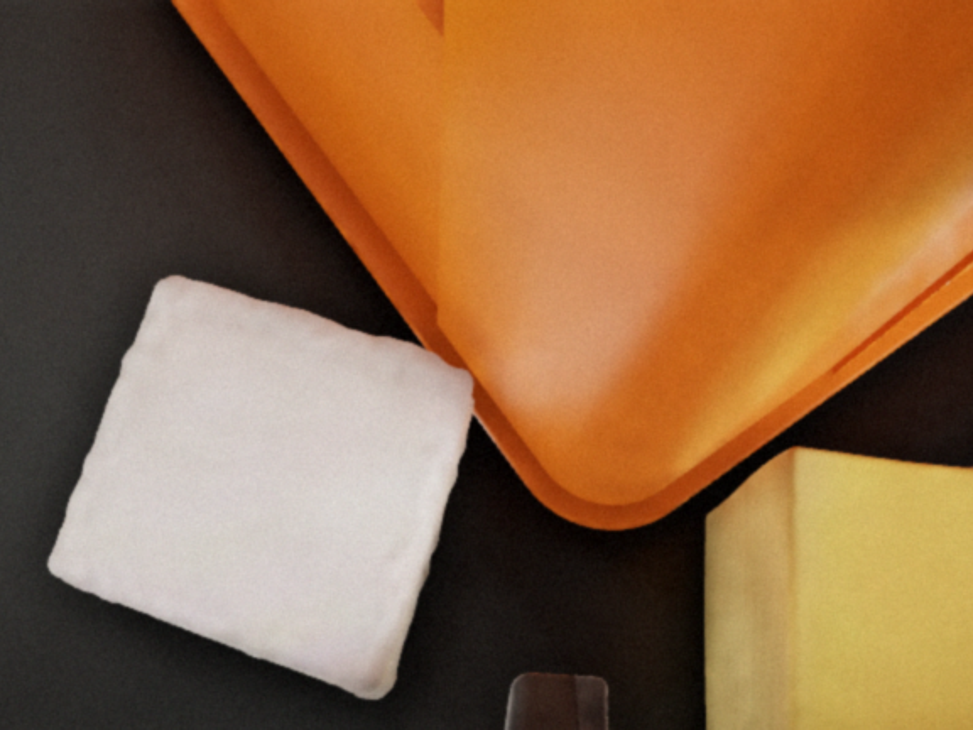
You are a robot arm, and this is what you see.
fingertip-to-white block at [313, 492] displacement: Left by 52 mm, up by 19 mm, forward by 17 mm
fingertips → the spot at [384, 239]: 76 mm
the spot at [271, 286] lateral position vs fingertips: Left by 61 mm
